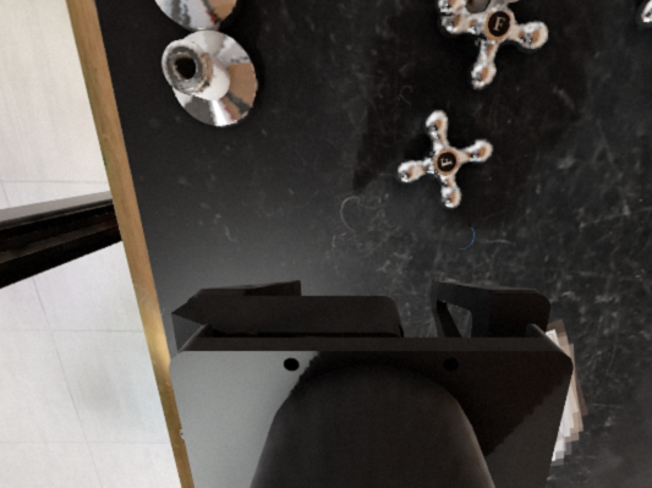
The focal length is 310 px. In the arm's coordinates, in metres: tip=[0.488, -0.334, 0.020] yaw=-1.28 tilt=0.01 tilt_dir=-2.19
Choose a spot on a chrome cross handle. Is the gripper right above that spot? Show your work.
Chrome cross handle: at (439, 165)
Going straight down, the gripper lands at: (364, 254)
Error right in the image ≈ 0.049 m
Error up in the image ≈ 0.070 m
Image right, in the arm's axes = (cos(yaw), sin(yaw)) = (cos(-1.28), sin(-1.28)) = (0.287, -0.958)
Image up, in the arm's axes = (-sin(yaw), cos(yaw)) = (0.958, 0.287)
Move = error right × image right + error up × image up = 0.049 × (0.287, -0.958) + 0.070 × (0.958, 0.287) = (0.081, -0.027) m
New position = tip + move = (0.488, -0.334) + (0.081, -0.027) = (0.569, -0.361) m
Length of the move = √(0.081² + (-0.027)²) = 0.085 m
Lined up (within 0.02 m)? 0.085 ≥ 0.02, so no
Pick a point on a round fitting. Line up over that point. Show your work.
Round fitting: at (220, 103)
Going straight down, the gripper lands at: (364, 254)
Error right in the image ≈ -0.094 m
Error up in the image ≈ 0.109 m
Image right, in the arm's axes = (cos(yaw), sin(yaw)) = (cos(-1.28), sin(-1.28)) = (0.287, -0.958)
Image up, in the arm's axes = (-sin(yaw), cos(yaw)) = (0.958, 0.287)
Move = error right × image right + error up × image up = -0.094 × (0.287, -0.958) + 0.109 × (0.958, 0.287) = (0.077, 0.121) m
New position = tip + move = (0.488, -0.334) + (0.077, 0.121) = (0.565, -0.213) m
Length of the move = √(0.077² + 0.121²) = 0.143 m
Already lined up (within 0.02 m)? 0.143 ≥ 0.02, so no
